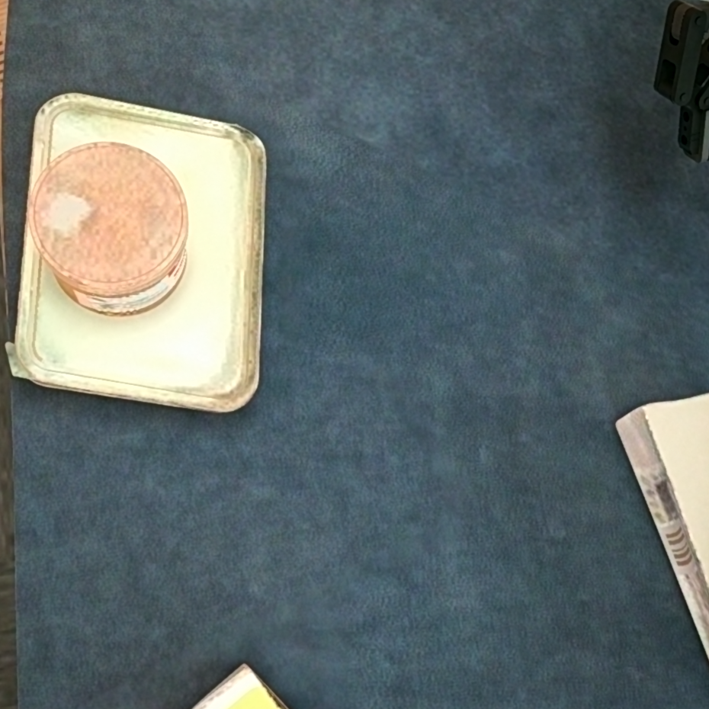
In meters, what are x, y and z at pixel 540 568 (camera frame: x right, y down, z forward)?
(0.128, 0.147, 0.817)

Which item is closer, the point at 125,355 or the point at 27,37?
the point at 125,355

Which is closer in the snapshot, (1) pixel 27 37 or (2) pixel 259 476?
(2) pixel 259 476

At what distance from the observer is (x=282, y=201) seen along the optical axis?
2.806 ft

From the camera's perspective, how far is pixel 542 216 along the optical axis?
89.0 centimetres

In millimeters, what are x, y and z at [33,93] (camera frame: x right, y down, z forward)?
(-229, -187, 843)

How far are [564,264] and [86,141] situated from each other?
0.357 m

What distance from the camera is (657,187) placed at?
914 millimetres

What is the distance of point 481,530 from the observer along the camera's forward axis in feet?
2.679

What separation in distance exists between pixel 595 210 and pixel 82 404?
40.7cm

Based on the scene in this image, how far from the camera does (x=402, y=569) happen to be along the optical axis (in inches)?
31.48

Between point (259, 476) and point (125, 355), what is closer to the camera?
point (125, 355)

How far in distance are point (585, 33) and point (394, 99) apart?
0.172 meters

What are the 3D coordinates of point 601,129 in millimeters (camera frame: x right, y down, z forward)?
(193, -175, 919)

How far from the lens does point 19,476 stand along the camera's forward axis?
77.1 centimetres

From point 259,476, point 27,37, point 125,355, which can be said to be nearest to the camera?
point 125,355

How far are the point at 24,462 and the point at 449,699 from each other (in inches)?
12.60

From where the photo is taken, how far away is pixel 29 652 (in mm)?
743

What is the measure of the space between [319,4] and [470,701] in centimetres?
52.3

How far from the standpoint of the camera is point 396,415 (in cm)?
82.8

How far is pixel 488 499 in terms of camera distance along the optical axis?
0.823 meters

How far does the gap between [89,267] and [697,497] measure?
43.2 cm

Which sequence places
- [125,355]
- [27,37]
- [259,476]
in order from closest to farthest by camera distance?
[125,355]
[259,476]
[27,37]
